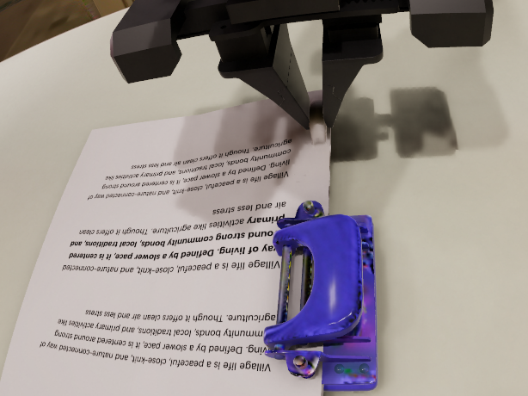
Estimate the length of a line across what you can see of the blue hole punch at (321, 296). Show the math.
Real size ~ 4.8 cm
Edge pixels: (278, 296), (376, 296)
Size in pixels = 376 - 278 = 98 px
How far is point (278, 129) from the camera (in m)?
0.28
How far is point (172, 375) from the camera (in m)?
0.20
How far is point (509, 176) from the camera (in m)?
0.25
